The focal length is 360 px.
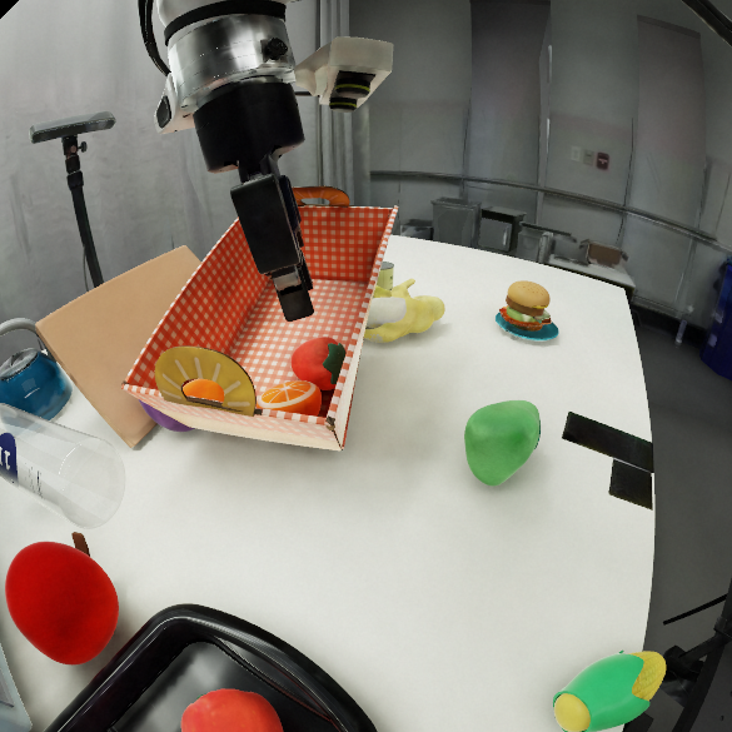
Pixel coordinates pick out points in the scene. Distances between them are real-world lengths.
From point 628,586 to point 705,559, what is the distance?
129.8 cm

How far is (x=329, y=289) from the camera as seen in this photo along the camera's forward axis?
421 millimetres

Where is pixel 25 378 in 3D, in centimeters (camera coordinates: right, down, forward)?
(-42.1, 0.6, 31.2)

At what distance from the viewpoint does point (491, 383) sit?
0.398 metres

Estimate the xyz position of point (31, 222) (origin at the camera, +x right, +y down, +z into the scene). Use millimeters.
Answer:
(-940, -424, 666)

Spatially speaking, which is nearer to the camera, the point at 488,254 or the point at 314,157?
the point at 488,254

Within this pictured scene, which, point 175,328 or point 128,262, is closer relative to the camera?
point 175,328

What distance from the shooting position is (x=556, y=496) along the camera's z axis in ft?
0.856

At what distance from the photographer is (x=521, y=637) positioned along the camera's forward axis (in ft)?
0.549

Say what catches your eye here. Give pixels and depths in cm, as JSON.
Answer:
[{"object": "clear plastic bottle", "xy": [19, 454], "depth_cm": 20.1}, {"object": "green pear", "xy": [511, 442], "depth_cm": 23.7}, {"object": "red fruit", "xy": [76, 617], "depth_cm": 12.1}, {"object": "toy hamburger", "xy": [526, 300], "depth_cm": 47.2}, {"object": "banana plush", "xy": [387, 307], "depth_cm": 46.0}]

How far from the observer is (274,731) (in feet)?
0.335

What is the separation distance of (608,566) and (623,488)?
0.288ft

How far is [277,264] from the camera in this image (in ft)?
0.699

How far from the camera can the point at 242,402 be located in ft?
0.718

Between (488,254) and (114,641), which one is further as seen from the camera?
(488,254)

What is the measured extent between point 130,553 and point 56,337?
0.786 ft

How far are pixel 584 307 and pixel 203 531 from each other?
69.8 centimetres

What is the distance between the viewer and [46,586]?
117 millimetres
